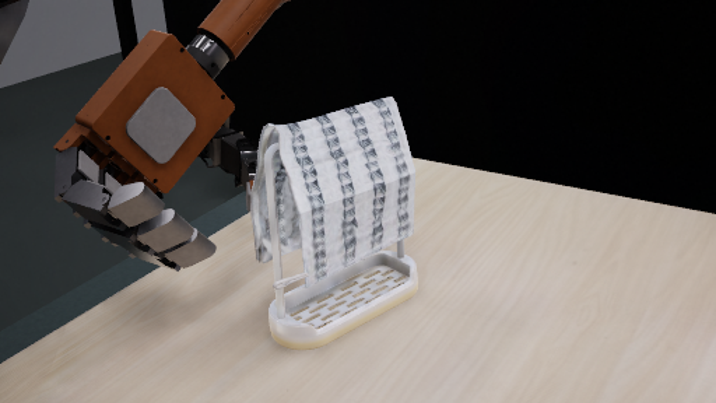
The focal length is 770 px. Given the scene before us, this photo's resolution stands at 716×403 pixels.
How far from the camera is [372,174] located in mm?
679

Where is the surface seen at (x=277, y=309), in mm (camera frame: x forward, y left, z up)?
(699, 73, -98)

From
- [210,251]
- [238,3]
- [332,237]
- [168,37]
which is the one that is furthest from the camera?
[238,3]

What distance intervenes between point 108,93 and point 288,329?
29.0 centimetres

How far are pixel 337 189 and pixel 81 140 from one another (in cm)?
27.1

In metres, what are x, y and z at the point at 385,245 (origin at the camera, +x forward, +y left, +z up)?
(0.716, -0.025, -0.041)

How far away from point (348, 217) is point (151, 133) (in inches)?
9.45

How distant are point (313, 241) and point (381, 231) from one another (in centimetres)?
8.0

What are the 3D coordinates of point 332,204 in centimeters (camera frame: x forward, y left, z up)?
(65.3, 2.2, -0.3)

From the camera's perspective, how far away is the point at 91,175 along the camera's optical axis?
0.729 metres

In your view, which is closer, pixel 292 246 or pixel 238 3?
pixel 292 246

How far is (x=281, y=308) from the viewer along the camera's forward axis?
69.8cm

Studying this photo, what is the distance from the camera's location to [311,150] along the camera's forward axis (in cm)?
64.9

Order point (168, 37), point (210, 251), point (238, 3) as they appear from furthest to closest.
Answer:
point (238, 3)
point (168, 37)
point (210, 251)

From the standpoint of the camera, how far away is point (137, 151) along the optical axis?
0.776 metres

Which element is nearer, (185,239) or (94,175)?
(185,239)

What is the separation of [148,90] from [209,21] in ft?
0.338

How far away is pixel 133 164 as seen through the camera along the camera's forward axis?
776 mm

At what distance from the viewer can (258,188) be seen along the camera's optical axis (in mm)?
680

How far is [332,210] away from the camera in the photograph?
655 millimetres

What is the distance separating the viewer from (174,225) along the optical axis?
0.673m

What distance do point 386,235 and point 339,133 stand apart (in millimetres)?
109

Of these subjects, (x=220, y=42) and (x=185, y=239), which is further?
(x=220, y=42)
